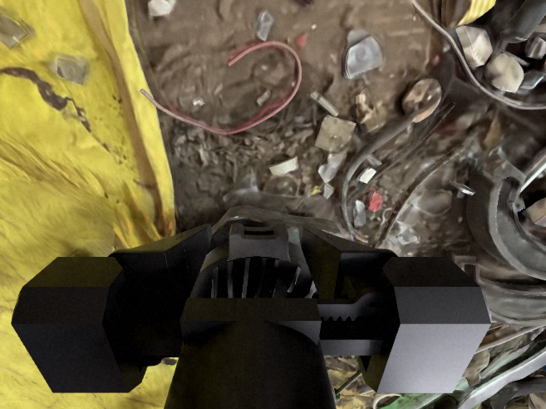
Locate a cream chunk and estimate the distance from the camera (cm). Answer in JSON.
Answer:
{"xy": [507, 75], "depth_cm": 20.3}

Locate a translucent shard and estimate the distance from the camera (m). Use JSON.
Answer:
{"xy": [15, 32], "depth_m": 0.166}

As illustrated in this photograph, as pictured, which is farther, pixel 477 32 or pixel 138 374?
pixel 477 32

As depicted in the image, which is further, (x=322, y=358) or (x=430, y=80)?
(x=430, y=80)

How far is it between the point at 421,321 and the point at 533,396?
0.49 meters

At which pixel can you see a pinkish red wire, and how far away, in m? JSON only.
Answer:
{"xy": [289, 49], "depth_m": 0.187}

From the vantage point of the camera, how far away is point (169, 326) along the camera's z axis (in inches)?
4.22

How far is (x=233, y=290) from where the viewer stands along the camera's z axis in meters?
0.20

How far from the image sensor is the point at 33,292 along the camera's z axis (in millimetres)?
90

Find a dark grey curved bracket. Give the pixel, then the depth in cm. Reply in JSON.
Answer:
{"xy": [499, 235], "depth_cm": 22.2}

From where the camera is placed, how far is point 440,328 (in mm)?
96

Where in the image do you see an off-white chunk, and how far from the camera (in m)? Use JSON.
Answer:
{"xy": [476, 56], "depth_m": 0.196}

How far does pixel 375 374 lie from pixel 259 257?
3.83 inches

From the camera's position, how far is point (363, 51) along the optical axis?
0.19m

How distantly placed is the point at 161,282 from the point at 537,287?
0.33 metres

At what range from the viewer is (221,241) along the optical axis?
0.20 meters

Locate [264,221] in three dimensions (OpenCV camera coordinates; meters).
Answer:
(-0.008, 0.014, 0.200)

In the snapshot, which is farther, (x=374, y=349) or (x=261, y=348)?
(x=374, y=349)

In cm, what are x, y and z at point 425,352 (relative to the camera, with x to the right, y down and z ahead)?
(5.9, 5.8, 10.2)

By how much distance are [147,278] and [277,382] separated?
8.1 cm

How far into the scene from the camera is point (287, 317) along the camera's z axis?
0.09 metres

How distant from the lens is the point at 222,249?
0.20 m
